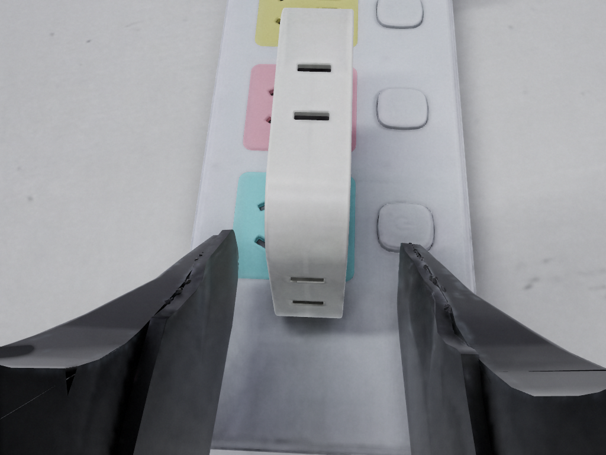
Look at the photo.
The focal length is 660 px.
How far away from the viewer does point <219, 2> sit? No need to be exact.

27 cm

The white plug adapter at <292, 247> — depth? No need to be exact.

13 cm

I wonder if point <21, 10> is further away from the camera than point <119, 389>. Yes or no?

yes

